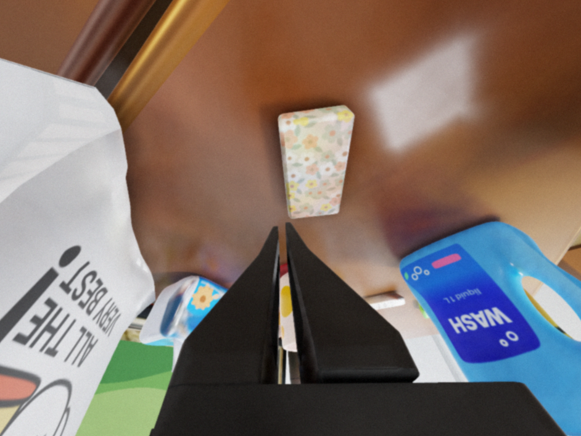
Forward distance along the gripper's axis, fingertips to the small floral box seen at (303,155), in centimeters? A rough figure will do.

6 centimetres

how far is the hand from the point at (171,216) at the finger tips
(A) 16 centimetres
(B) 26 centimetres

A

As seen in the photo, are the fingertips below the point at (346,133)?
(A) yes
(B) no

A

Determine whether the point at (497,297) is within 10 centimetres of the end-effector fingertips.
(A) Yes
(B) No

B

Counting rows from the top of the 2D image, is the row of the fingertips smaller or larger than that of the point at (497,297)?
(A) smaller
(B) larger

A

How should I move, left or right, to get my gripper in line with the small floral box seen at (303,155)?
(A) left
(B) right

B

